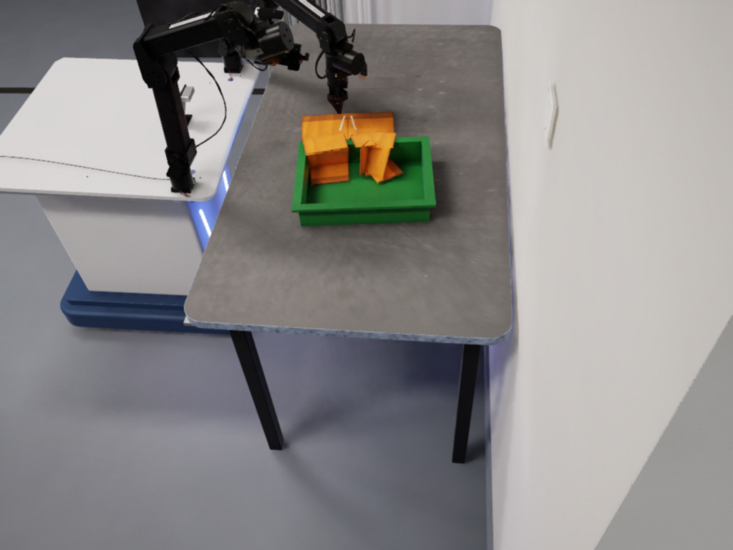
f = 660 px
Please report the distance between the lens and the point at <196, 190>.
1.83m
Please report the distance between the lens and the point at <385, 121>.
1.99m
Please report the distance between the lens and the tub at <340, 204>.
1.66m
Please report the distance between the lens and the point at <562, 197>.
1.02m
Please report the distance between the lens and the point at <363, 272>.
1.60m
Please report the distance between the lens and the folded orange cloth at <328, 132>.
1.97m
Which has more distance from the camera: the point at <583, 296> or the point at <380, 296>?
The point at <380, 296>
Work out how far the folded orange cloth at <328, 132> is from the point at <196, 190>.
0.43m
